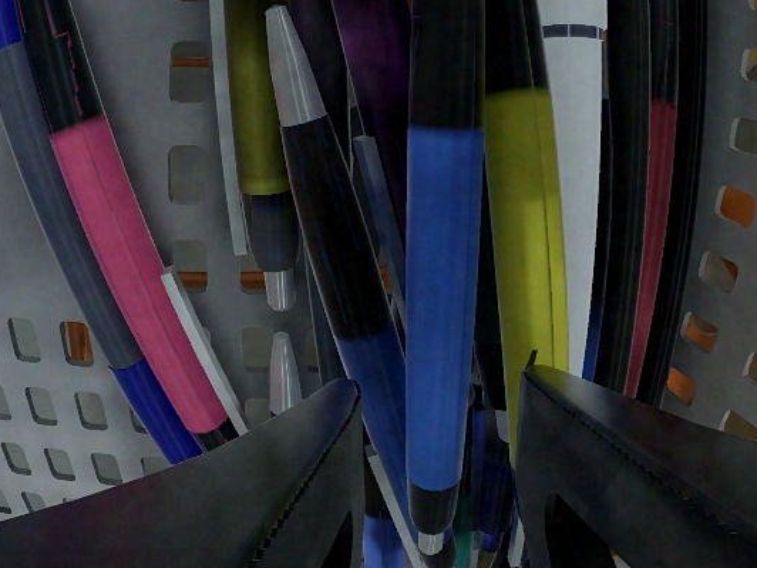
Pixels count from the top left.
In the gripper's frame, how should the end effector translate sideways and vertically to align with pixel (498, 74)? It's 9mm right and 44mm up.
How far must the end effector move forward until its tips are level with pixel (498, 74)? 16mm or so.
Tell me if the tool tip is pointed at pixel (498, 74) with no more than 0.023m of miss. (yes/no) no
